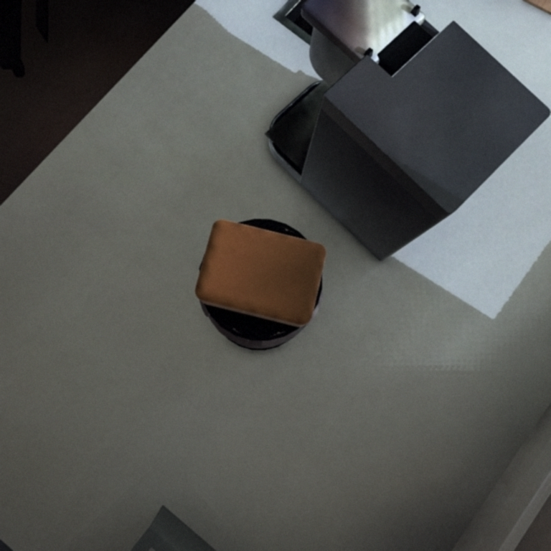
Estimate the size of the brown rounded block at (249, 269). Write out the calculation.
Actual size ≈ 13.6 cm
Endpoints: (203, 258), (318, 287)
Apparent size = √((318 − 203)² + (287 − 258)²) = 119 px
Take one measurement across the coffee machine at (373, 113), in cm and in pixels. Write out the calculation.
Actual size ≈ 36.2 cm
Endpoints: (303, 187), (459, 25)
Apparent size = √((459 − 303)² + (187 − 25)²) = 225 px
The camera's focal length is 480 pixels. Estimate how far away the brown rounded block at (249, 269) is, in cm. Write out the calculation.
Distance = focal length × actual size ÷ apparent size = 480 × 13.6 ÷ 119 = 54.9 cm
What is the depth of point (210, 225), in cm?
91.1
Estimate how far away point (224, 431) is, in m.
0.851
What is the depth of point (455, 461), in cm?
85.9
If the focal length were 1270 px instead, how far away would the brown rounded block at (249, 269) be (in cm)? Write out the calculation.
Distance = focal length × actual size ÷ apparent size = 1270 × 13.6 ÷ 119 = 145.1 cm
